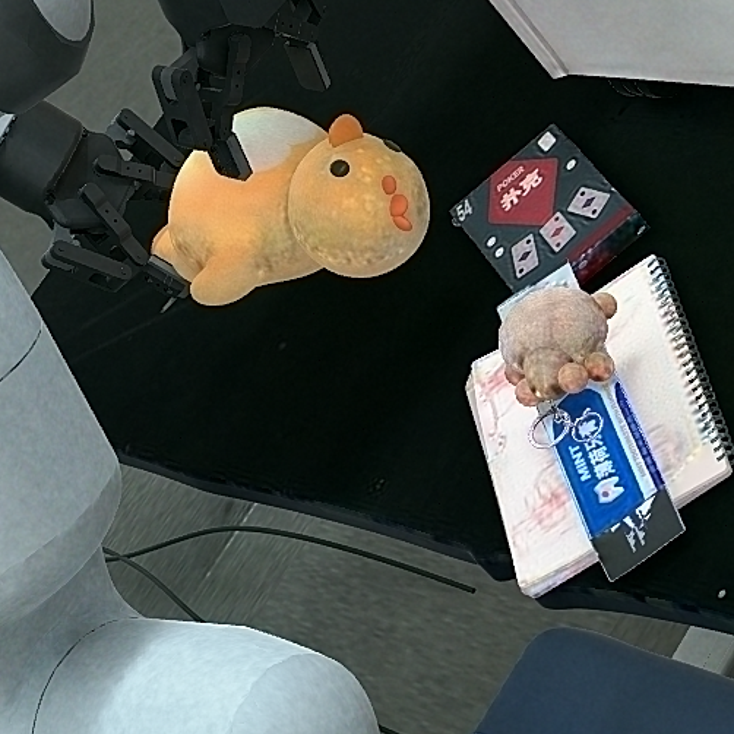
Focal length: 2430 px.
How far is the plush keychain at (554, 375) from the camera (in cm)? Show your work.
Real size ≈ 9.9 cm
Edges: (551, 447), (559, 286)
Size in pixels = √((559 − 551)² + (447 − 286)²) = 161 px
Depth = focal length × real size ÷ size in pixels = 2430 × 9.9 ÷ 161 = 149.4 cm
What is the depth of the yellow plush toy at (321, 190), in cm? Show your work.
Real size ≈ 18.1 cm
Edges: (168, 219), (419, 172)
Size in pixels = √((419 − 168)² + (219 − 172)²) = 255 px
Depth = focal length × real size ÷ size in pixels = 2430 × 18.1 ÷ 255 = 172.5 cm
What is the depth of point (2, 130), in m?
1.660
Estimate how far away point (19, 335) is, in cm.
96.7
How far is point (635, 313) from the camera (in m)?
1.564
